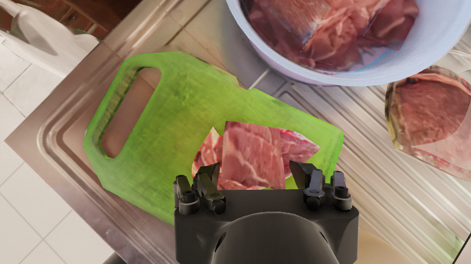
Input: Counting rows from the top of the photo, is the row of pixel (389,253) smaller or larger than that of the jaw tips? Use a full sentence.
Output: The row number is larger for pixel (389,253).
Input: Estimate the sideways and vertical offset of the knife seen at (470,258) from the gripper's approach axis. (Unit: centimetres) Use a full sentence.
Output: The in-plane displacement from the gripper axis to the knife seen at (470,258) amounts to 25.9 centimetres to the right and 12.5 centimetres down.
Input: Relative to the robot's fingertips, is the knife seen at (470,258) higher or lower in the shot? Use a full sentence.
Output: In the shot, the knife seen at (470,258) appears lower than the robot's fingertips.
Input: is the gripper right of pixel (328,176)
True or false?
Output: False
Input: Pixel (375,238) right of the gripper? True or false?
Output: True
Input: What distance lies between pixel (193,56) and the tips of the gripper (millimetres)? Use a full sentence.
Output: The straight-line distance between the gripper tips and pixel (193,56) is 154 millimetres.
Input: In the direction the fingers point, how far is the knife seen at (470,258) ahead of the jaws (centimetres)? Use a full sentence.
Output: Measured along the approach axis, the fingertips are short of the knife seen at (470,258) by 3.0 centimetres.
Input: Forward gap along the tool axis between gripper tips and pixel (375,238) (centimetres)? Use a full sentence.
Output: Looking down the gripper's axis, the fingertips are behind pixel (375,238) by 1.1 centimetres.
